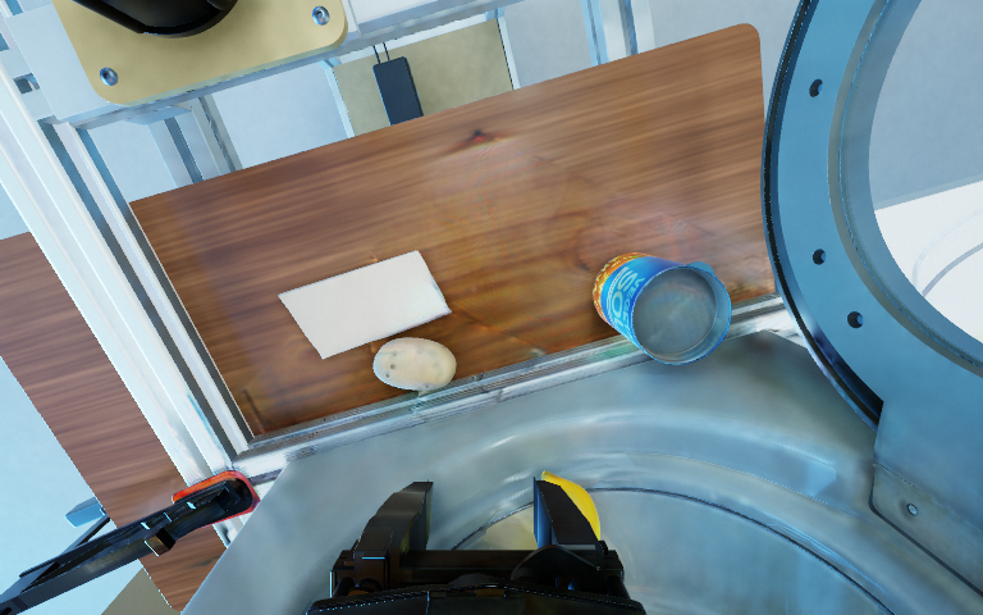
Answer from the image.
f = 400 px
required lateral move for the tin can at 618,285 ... Right.
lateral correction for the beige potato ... Left.
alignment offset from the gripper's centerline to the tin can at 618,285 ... Right 9 cm, then up 10 cm.
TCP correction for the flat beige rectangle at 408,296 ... Left 6 cm, then up 9 cm.
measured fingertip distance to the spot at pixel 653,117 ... 28 cm.
